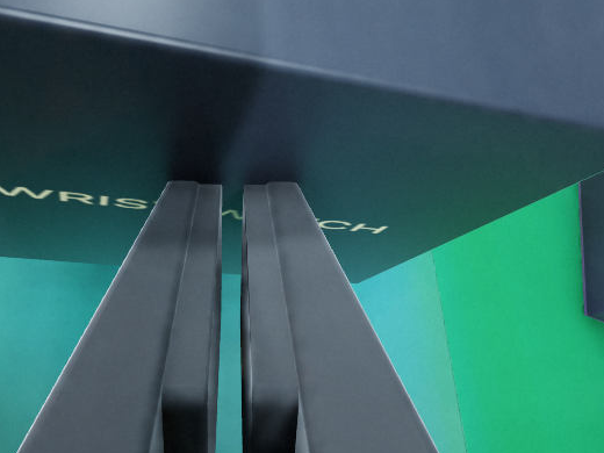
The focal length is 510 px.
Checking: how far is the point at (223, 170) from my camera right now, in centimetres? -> 6.4 centimetres
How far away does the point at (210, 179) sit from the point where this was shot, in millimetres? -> 66 millimetres
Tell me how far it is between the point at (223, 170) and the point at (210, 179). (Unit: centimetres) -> 0.3 centimetres
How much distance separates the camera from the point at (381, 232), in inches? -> 3.5 inches
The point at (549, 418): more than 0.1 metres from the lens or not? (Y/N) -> Y
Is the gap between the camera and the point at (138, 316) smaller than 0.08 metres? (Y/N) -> Y
